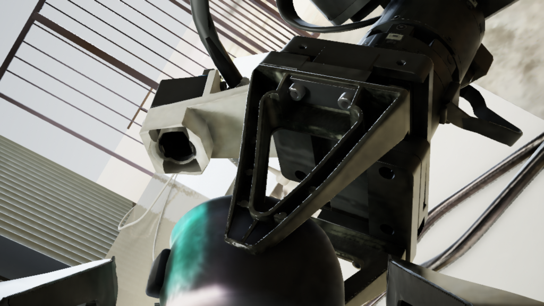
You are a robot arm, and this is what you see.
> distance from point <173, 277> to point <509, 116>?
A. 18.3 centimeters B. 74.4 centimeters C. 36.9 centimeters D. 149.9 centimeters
C
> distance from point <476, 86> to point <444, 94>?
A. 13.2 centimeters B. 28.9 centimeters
B
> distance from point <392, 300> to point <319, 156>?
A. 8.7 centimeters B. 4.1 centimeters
A
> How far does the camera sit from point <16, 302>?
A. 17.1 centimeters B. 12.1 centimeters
B
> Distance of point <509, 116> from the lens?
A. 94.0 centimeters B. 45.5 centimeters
B
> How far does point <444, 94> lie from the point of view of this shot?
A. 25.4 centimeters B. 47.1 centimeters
A
